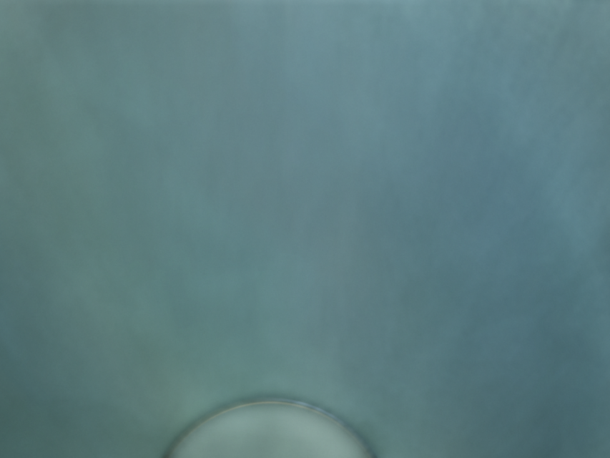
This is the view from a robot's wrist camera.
How far is the point at [386, 134] from me, looking through this camera? Measure in cm.
=> 11.5 centimeters.
Am I right that the point at [214, 123] is closer to the camera than the point at [98, 433], or not?
=> Yes.
The point at [192, 231] or the point at [366, 78], farther from camera?
=> The point at [192, 231].
Between the point at [214, 123] and the point at [86, 192], what's the distance? Measure in cm.
=> 2.1 centimeters.
How much distance separates the camera from the point at [86, 192]? Measure in cm.
=> 11.7 centimeters.
What's the z-distance of the point at [327, 65] from the camera? Measure in cm.
=> 11.0 centimeters.
